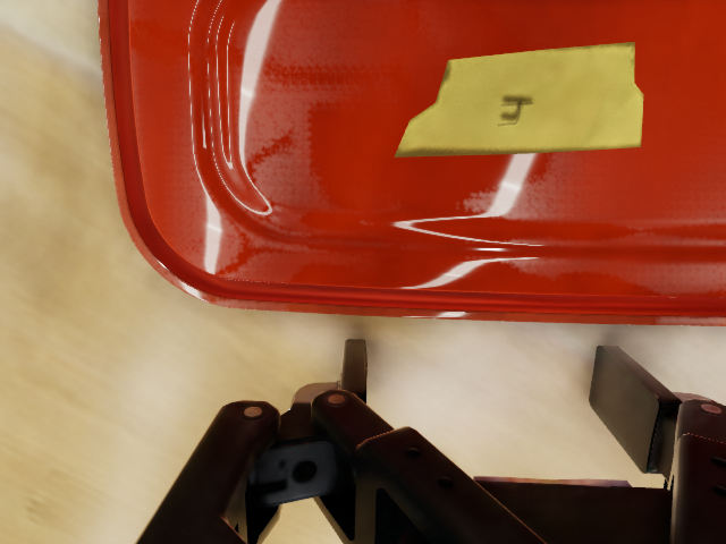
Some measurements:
measured depth of the surface at (x=471, y=18) (centimeters) = 12.2
measured depth of the surface at (x=478, y=204) (centimeters) = 13.2
measured depth of the surface at (x=404, y=24) (centimeters) = 12.3
measured depth of the surface at (x=218, y=489) (centimeters) = 8.3
measured depth of the surface at (x=138, y=239) (centimeters) = 14.1
